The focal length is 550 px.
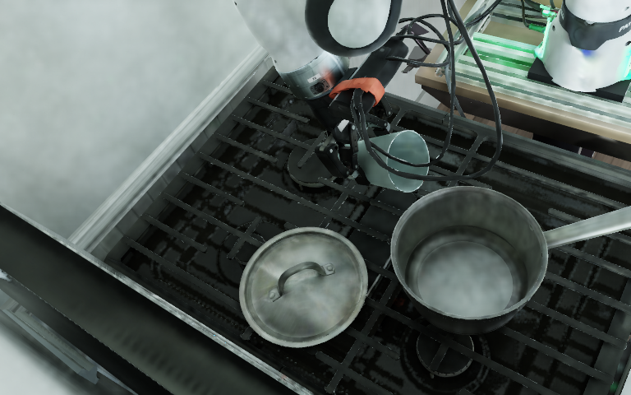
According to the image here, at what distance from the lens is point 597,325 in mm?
751

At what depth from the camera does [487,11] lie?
113.2cm

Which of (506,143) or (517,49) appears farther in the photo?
(517,49)

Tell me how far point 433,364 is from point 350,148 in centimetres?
31.4

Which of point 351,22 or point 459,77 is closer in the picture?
point 351,22

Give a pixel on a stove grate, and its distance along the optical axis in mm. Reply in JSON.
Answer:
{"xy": [619, 324], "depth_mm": 718}

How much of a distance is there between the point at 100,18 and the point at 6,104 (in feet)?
0.63

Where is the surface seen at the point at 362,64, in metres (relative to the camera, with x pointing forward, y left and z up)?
(0.696, -0.060, 0.167)

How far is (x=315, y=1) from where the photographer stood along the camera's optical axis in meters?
0.56

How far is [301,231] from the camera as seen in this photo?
2.878 ft

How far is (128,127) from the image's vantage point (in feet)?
3.23

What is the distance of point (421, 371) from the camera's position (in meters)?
0.78

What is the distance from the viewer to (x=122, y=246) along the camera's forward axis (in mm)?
941

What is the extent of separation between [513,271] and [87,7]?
2.417ft

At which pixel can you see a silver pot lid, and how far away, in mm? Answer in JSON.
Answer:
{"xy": [305, 305], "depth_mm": 797}

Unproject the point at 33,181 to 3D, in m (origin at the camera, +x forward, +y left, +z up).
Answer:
(0.868, 0.444, 0.025)

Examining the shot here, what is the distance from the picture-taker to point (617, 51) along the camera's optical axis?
0.94 m

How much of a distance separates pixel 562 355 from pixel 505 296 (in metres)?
0.10

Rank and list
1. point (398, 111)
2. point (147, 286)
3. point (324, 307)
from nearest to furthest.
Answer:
point (324, 307) < point (147, 286) < point (398, 111)
